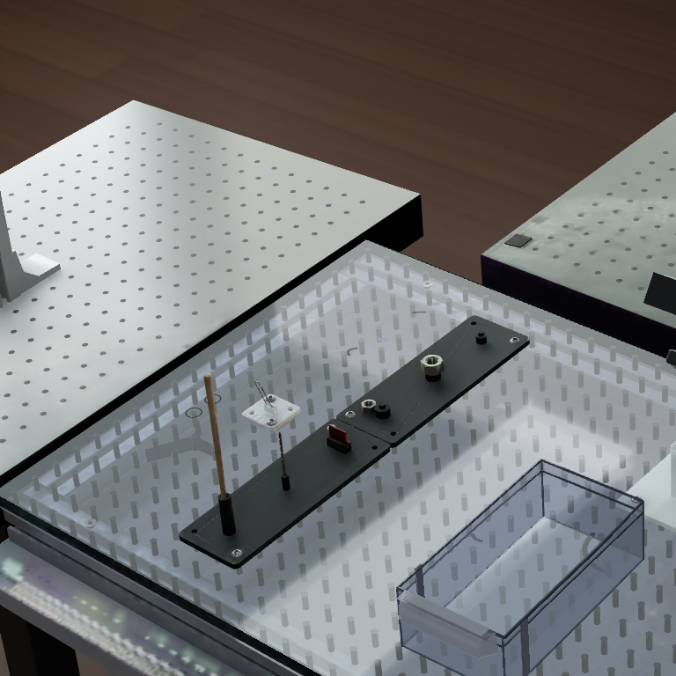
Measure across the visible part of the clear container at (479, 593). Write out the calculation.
Actual span ~ 11.8 cm
Opposite edges: (470, 521), (575, 627)
Apparent span = sqrt((575 - 470)**2 + (627 - 521)**2) = 149 px
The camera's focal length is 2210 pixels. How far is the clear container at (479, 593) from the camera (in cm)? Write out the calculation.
Depth = focal length * actual span / apparent span = 2210 * 11.8 / 149 = 175.0 cm
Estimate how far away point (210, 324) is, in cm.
212.7
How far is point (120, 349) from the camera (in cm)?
210.4
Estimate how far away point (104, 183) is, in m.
2.366
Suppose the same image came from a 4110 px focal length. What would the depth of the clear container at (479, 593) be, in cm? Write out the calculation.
Depth = focal length * actual span / apparent span = 4110 * 11.8 / 149 = 325.5 cm
